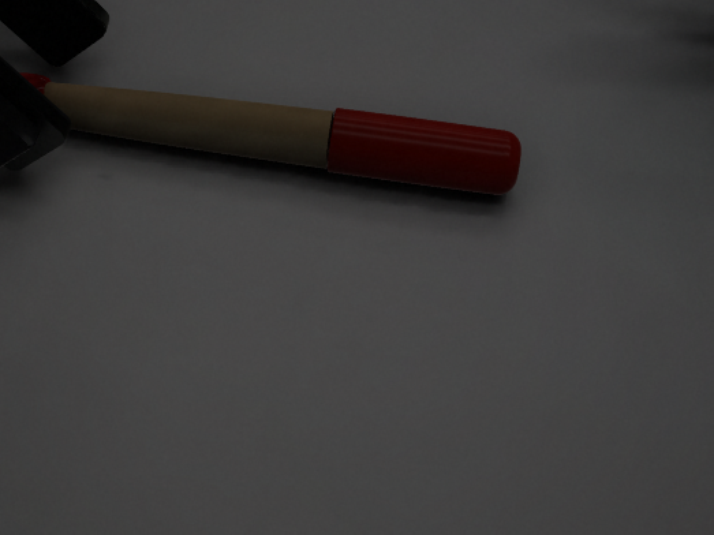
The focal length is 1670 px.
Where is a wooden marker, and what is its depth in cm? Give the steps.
Location: (120, 112)
Edges: (169, 145), (176, 94)
Span in pixels = √((176 − 169)² + (145 − 94)²) = 51 px
Physical span ≈ 1.3 cm
Depth = focal length × physical span ÷ span in pixels = 1670 × 1.3 ÷ 51 = 42.6 cm
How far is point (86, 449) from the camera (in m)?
0.359
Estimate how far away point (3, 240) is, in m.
0.403
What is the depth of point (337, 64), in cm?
46.0
